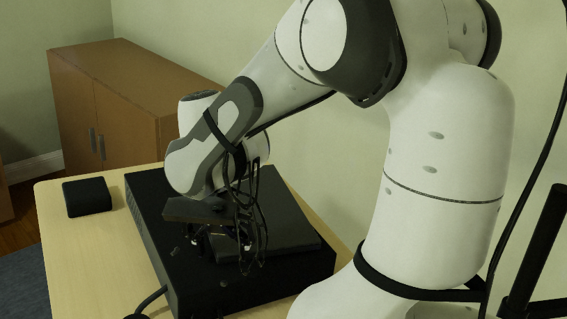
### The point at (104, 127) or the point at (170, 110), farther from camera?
The point at (104, 127).

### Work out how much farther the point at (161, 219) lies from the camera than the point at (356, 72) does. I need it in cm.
Around 70.4 cm.

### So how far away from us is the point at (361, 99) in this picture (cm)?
Around 47.0 cm.

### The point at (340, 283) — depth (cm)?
Around 52.1 cm.

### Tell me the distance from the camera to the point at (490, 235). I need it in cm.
Around 46.7 cm.

